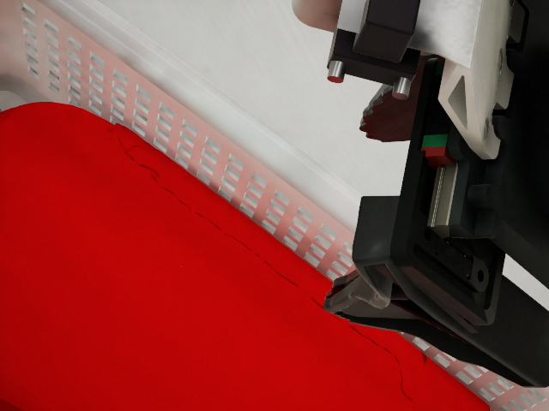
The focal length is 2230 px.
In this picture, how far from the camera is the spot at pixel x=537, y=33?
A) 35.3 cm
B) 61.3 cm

B

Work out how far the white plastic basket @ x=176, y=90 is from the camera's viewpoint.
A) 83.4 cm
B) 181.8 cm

A

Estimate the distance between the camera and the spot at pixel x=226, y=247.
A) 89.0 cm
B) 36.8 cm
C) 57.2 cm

A

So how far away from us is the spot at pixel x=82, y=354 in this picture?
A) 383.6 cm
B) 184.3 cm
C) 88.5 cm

C

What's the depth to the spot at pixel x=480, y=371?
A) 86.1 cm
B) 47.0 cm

A

